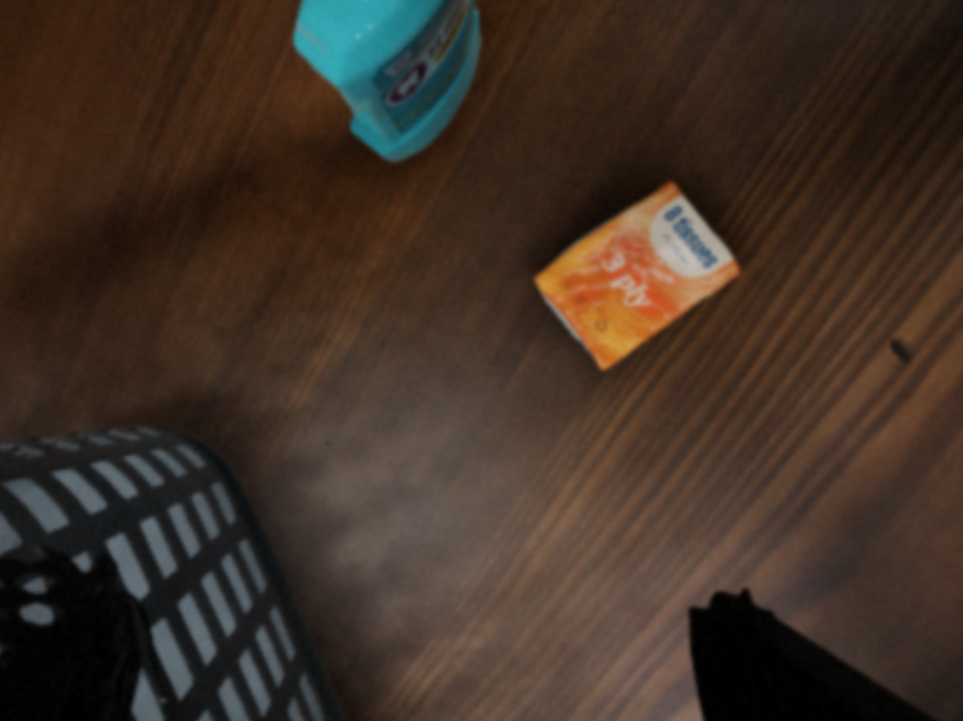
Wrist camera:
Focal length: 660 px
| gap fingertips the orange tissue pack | 25.4 cm |
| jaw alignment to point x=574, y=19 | right 7.7 cm, up 10.1 cm |
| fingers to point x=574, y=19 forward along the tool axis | 29.1 cm |
